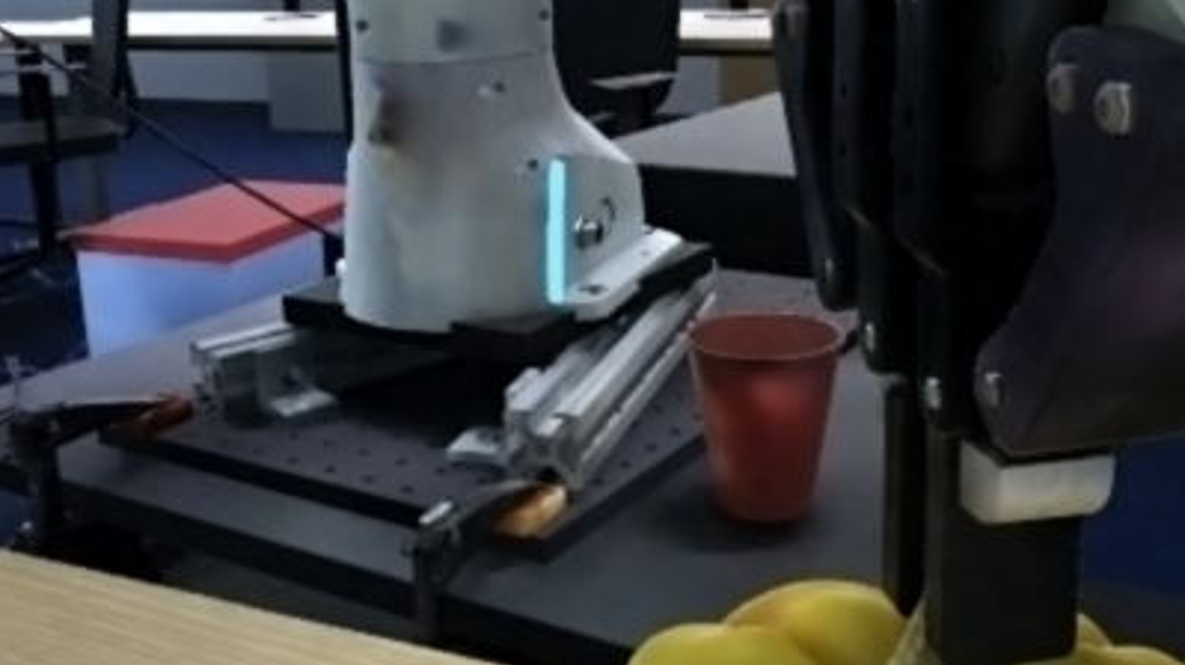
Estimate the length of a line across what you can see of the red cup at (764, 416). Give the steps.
Real span ~ 10.3 cm
Endpoints: (764, 311), (764, 522)
Span in pixels = 522 - 311 = 211 px
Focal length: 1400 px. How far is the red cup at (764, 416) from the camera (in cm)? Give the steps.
Distance from the camera = focal length * real span / span in pixels = 1400 * 10.3 / 211 = 68.3 cm
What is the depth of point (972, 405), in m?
0.189
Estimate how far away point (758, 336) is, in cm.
69.0
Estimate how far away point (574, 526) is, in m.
0.637
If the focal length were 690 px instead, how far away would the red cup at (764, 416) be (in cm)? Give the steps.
Distance from the camera = focal length * real span / span in pixels = 690 * 10.3 / 211 = 33.7 cm
